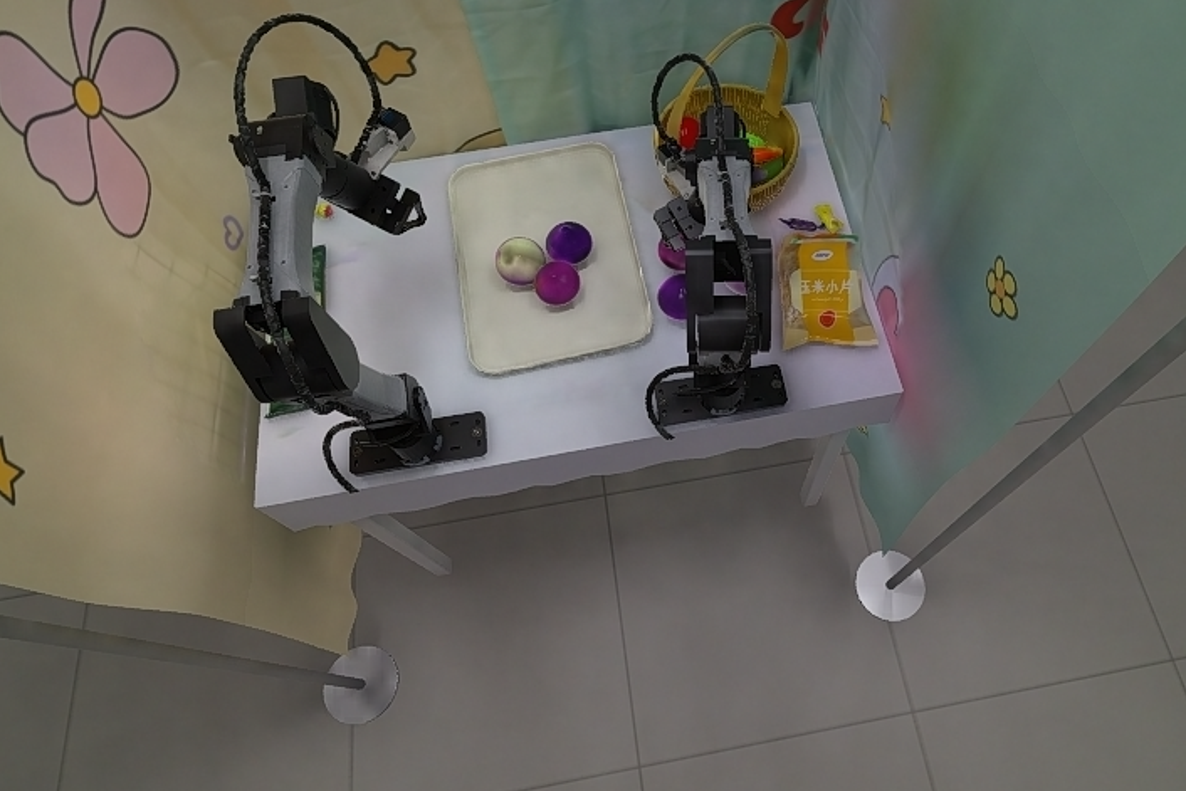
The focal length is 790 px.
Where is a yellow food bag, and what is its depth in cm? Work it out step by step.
Pixel: (829, 284)
Edge pixels: (781, 292), (861, 287)
Span in the image = sqrt((861 - 781)^2 + (292 - 287)^2) = 80 px
Physical span: about 12.9 cm
Depth = focal length * physical span / span in the image = 790 * 12.9 / 80 = 127.4 cm
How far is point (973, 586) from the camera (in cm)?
182.3
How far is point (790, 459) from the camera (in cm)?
195.7
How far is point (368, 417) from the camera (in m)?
0.974
